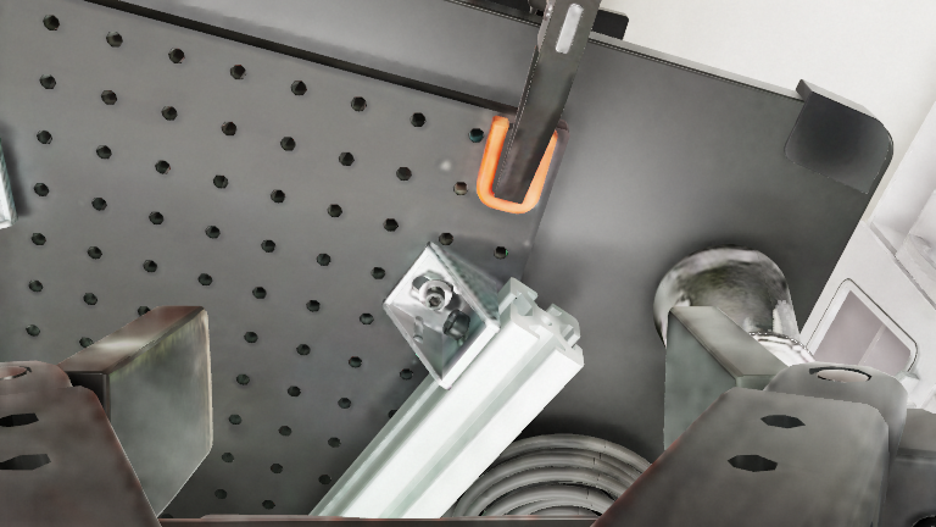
Prompt: How far in front of the tool tip does the spot at (791, 362) sit along the tool axis, ignoring sideways offset?
Response: Approximately 22.5 cm.

Prompt: Could you tell me how far to the left or right the spot at (791, 362) is from the fingers?
Response: Right by 13.5 cm.

Prompt: Looking at this frame, should the TCP go left to align with the spot at (363, 70)? Yes or no?
Response: Yes.

